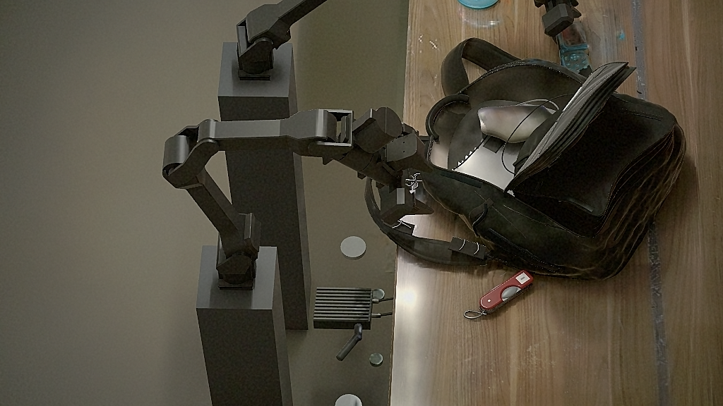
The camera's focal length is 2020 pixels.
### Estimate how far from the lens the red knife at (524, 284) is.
3.69 m

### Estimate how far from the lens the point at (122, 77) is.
5.15 m

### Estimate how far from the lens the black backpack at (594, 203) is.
3.60 m

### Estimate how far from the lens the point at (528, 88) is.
3.90 m

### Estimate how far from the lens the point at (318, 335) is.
4.68 m

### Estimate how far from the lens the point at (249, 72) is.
4.00 m

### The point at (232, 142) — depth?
3.38 m

